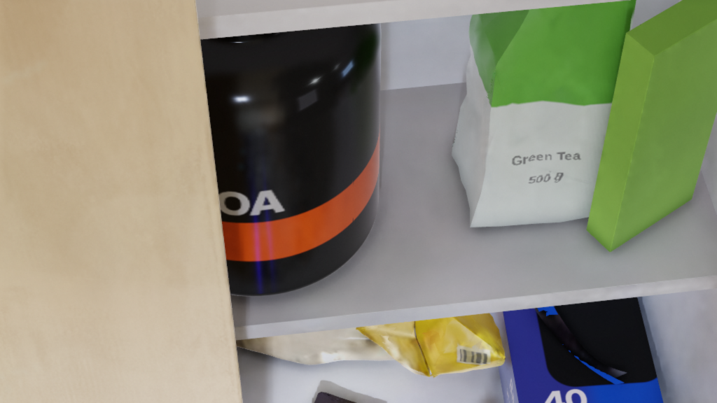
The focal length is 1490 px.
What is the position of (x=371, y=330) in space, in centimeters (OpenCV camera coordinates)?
(1.2, 12.3, 141.9)

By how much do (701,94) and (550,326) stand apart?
383mm

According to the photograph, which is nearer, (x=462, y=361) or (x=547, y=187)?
(x=547, y=187)

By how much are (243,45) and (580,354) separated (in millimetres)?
554

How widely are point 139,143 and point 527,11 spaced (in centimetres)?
32.2

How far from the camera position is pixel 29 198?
870 mm

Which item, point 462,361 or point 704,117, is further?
point 462,361

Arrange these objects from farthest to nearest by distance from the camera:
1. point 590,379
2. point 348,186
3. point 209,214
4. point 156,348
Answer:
1. point 590,379
2. point 348,186
3. point 156,348
4. point 209,214

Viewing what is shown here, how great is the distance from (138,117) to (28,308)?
194mm

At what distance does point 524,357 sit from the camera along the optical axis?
4.535 ft

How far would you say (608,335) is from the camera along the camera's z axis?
4.585 ft

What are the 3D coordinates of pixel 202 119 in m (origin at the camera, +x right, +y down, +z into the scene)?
(-0.087, -0.046, 0.836)

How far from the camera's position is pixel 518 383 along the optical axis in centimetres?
136.4

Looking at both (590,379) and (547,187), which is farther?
(590,379)

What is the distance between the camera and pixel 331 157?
103.8 centimetres

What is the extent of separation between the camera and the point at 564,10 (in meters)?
1.032

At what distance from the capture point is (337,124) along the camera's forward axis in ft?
3.335

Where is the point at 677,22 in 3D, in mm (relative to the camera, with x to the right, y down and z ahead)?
(216, -122, 1013)

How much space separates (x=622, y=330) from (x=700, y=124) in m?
0.340

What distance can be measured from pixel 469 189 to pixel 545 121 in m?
0.115

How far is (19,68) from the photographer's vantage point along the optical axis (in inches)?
30.95

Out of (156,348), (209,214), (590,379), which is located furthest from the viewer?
(590,379)

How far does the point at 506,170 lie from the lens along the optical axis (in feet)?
3.709
